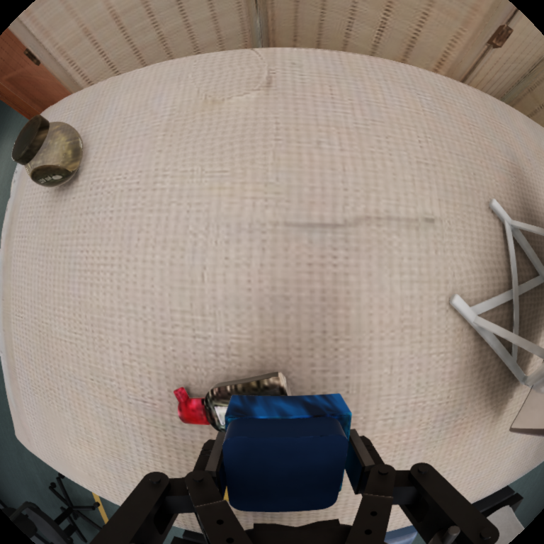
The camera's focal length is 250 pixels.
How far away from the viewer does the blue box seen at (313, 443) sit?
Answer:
3.6 in
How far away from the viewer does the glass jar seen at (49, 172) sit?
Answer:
7.9 in
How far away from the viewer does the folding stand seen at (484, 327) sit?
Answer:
7.4 in
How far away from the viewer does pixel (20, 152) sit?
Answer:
6.2 in
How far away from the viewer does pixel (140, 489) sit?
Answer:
2.5 in
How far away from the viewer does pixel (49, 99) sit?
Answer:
15.3 in
